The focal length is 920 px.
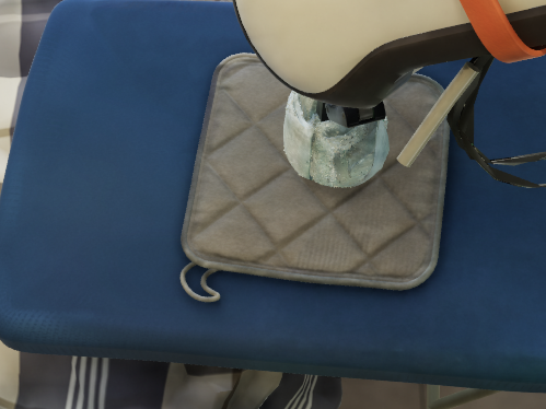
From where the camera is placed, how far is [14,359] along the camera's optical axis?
898 millimetres

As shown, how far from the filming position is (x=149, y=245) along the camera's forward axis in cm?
76.5

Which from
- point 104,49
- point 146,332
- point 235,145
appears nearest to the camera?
point 146,332

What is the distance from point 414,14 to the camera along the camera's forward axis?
326mm

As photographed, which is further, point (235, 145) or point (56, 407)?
point (56, 407)

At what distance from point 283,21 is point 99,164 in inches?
17.89

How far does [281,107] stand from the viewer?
0.812 metres

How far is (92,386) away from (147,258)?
0.181 metres

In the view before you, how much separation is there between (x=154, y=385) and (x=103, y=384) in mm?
49

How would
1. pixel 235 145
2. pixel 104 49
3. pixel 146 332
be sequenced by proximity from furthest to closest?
1. pixel 104 49
2. pixel 235 145
3. pixel 146 332

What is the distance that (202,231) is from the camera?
2.500 feet

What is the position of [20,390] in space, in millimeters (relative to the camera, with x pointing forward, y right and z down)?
(887, -245, 181)

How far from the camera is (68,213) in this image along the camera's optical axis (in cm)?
77.9

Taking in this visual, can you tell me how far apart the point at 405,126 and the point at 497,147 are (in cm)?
8.2

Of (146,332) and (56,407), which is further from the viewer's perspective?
(56,407)

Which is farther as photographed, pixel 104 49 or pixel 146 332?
pixel 104 49

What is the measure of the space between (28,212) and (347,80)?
474mm

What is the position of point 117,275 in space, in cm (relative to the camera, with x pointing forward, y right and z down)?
(75.4, -12.8, 5.8)

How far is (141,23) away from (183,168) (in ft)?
0.531

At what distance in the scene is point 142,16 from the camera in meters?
0.869

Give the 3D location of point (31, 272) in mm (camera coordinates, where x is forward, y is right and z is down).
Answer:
(756, -200, 56)

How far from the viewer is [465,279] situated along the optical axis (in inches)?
29.51

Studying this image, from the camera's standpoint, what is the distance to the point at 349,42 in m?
0.358
